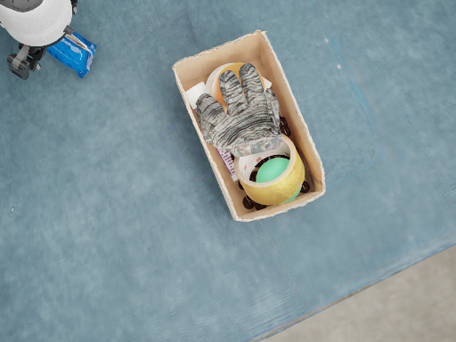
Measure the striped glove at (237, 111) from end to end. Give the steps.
True size ≈ 11.8 cm
Endpoints: (226, 71), (250, 154)
Size in the image = √((250 - 226)² + (154 - 71)²) = 86 px
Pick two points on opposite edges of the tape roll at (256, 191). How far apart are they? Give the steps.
True size ≈ 8.8 cm
Endpoints: (243, 187), (300, 158)
Size in the image = √((300 - 243)² + (187 - 158)²) = 64 px
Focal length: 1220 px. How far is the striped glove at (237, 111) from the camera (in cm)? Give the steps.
Distance = focal length × true size / size in the image = 1220 × 11.8 / 86 = 167.4 cm
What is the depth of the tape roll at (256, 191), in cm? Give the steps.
Distance = focal length × true size / size in the image = 1220 × 8.8 / 64 = 167.8 cm
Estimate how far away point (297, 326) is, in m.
2.507
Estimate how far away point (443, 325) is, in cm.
251.4
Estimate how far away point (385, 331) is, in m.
2.510
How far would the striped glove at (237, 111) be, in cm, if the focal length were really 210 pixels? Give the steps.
Distance = focal length × true size / size in the image = 210 × 11.8 / 86 = 28.8 cm
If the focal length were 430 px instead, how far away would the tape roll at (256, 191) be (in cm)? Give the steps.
Distance = focal length × true size / size in the image = 430 × 8.8 / 64 = 59.1 cm
